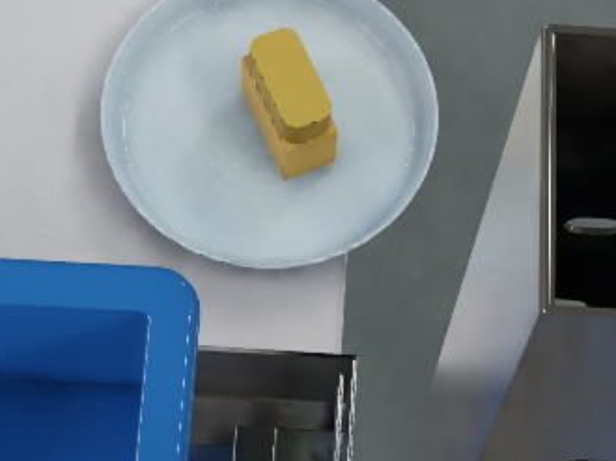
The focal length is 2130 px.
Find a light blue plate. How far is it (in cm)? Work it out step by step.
Pixel: (196, 187)
Edges: (101, 116), (438, 116)
Size in pixels = 438 - 101 = 337 px
True size ~ 18.5 cm
Depth = focal length * true size / size in pixels = 2130 * 18.5 / 337 = 116.9 cm
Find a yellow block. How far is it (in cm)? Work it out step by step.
Pixel: (275, 105)
Edges: (257, 35), (319, 167)
Size in pixels = sqrt((319 - 257)**2 + (167 - 35)**2) = 146 px
True size ~ 8.2 cm
Depth = focal length * true size / size in pixels = 2130 * 8.2 / 146 = 119.6 cm
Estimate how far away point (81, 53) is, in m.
1.20
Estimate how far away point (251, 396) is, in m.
1.00
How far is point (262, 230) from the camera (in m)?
1.15
